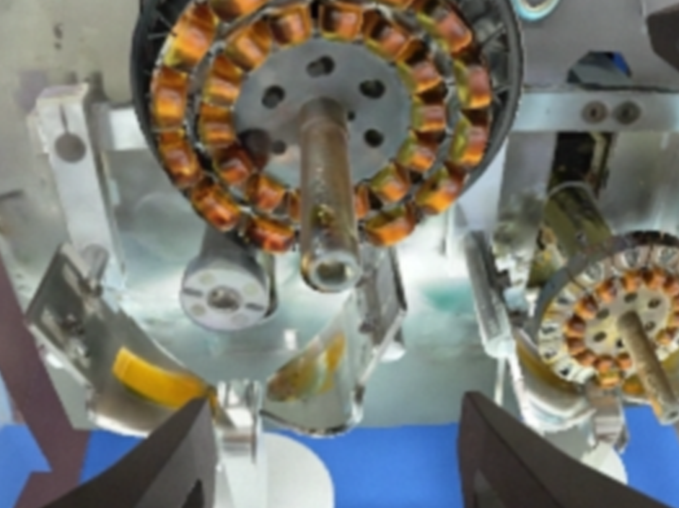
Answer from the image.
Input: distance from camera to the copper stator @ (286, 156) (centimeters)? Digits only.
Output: 25.8
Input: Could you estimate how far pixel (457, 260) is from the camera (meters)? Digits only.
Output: 0.479
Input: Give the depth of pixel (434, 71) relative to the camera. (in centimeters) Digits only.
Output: 23.1
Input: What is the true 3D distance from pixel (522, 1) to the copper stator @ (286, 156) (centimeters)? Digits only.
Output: 24.1
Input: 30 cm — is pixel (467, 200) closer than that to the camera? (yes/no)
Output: no
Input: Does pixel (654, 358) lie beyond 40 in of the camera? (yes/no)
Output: no
